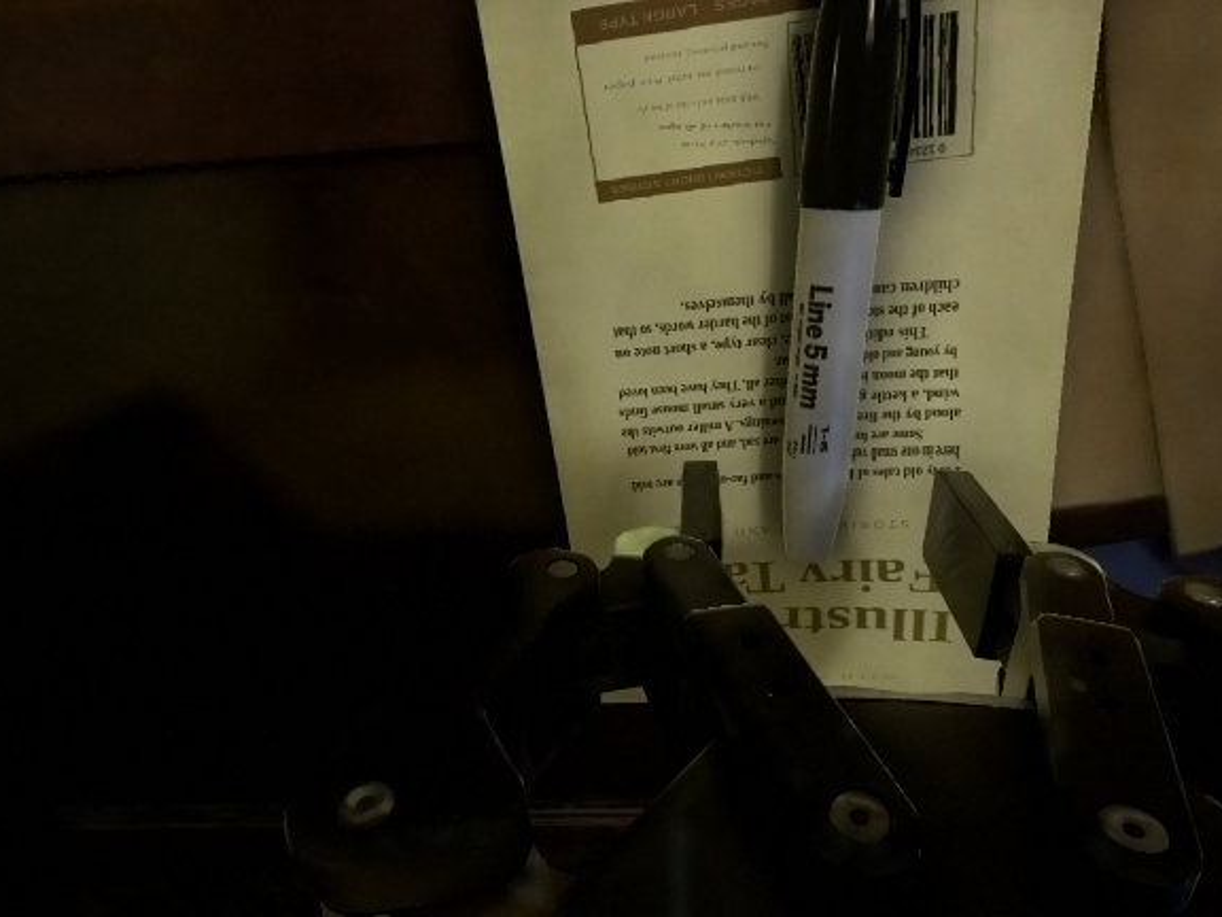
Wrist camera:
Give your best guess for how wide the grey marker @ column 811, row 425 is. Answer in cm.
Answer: approximately 1.6 centimetres
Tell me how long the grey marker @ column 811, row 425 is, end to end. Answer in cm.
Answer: approximately 8.6 centimetres
